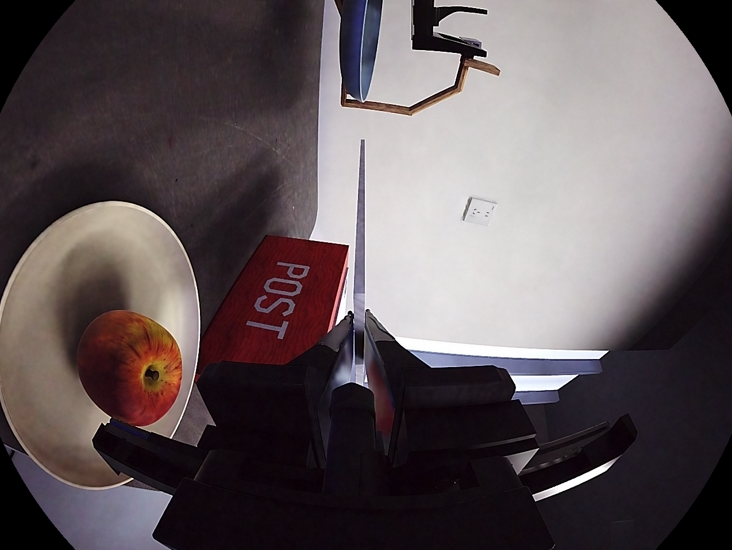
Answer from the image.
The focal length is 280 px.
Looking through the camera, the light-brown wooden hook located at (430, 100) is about 0.30 metres away.
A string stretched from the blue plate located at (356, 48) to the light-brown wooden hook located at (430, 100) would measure 0.15 metres.
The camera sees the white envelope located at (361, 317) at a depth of 0.10 metres.
